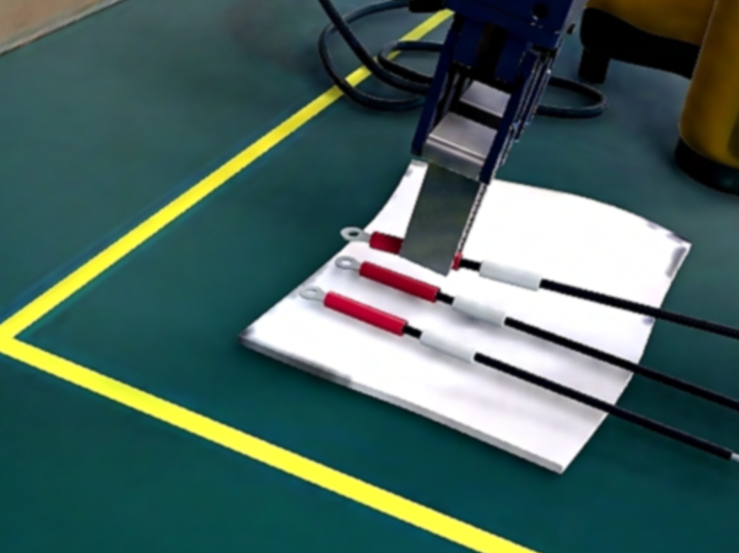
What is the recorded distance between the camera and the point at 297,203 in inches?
23.71

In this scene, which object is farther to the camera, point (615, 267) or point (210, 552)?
point (615, 267)

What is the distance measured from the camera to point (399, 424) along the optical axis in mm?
454

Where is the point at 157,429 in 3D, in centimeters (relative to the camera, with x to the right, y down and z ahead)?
(-8.3, 6.0, 43.5)

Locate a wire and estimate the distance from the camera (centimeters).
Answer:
[502, 271], 46.4 centimeters

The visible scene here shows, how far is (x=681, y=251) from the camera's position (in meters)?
0.591

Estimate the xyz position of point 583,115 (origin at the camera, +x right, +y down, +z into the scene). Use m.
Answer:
(0.134, -0.101, 0.729)

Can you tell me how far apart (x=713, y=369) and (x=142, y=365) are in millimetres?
251

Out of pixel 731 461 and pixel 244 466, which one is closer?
pixel 244 466

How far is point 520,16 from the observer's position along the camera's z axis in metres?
0.374

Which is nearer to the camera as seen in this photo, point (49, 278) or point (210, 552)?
point (210, 552)

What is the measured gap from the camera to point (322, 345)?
485 millimetres

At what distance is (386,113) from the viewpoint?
2.338ft

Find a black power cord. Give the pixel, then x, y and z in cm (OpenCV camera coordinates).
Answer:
(377,67), at (0.5, -13.1, 71.6)

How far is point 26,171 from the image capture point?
1.974 feet

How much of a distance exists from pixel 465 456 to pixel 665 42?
1.208 feet

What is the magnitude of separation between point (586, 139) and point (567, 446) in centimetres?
30.7

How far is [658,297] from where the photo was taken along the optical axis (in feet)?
1.799

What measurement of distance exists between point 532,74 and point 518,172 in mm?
269
